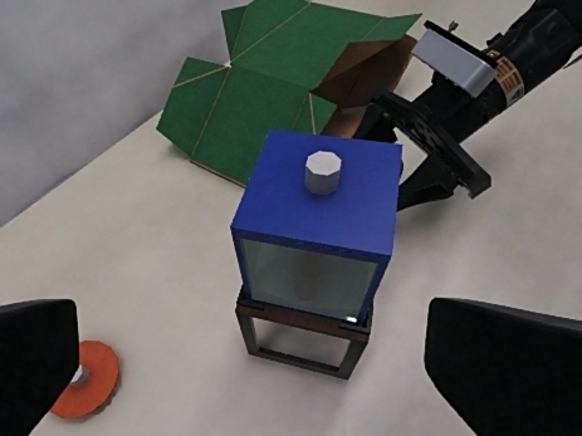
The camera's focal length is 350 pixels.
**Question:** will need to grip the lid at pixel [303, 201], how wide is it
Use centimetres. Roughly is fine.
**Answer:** 8 centimetres.

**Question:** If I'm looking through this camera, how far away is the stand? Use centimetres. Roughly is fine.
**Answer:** 24 centimetres.

